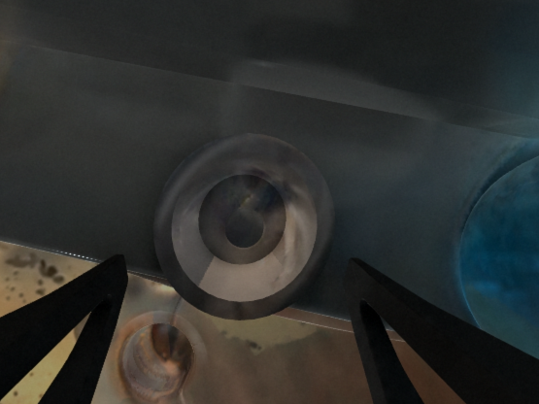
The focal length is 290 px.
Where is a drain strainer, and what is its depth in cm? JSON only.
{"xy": [243, 256], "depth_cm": 12.9}
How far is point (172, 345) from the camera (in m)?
0.337
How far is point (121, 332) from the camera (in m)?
0.302
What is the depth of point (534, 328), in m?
0.094
